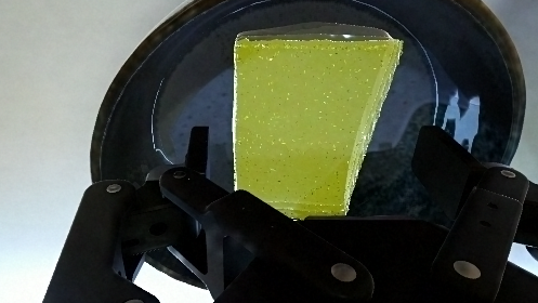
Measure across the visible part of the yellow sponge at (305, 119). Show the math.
Actual span ≈ 6.9 cm
Endpoints: (232, 111), (374, 127)
Span in the image = √((374 − 232)² + (127 − 111)²) = 143 px
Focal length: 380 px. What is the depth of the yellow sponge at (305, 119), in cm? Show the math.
Depth = focal length × actual span / span in the image = 380 × 6.9 / 143 = 18.3 cm
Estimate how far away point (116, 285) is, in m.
0.077
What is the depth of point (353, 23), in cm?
17.0
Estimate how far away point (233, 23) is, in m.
0.167
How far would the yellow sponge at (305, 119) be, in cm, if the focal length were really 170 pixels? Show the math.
Depth = focal length × actual span / span in the image = 170 × 6.9 / 143 = 8.2 cm
